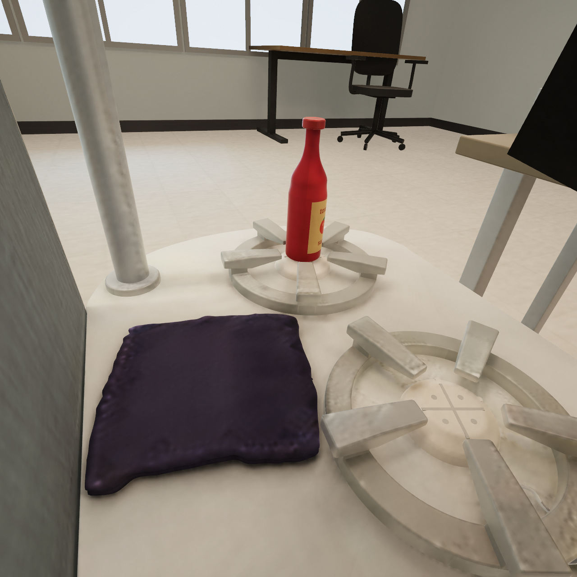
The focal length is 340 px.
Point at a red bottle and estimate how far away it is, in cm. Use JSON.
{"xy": [308, 186], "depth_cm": 25.4}
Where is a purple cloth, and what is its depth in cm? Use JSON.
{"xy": [151, 384], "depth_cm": 18.3}
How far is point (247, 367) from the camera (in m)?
0.197
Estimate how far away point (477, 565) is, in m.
0.124
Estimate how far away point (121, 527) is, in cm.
13.5
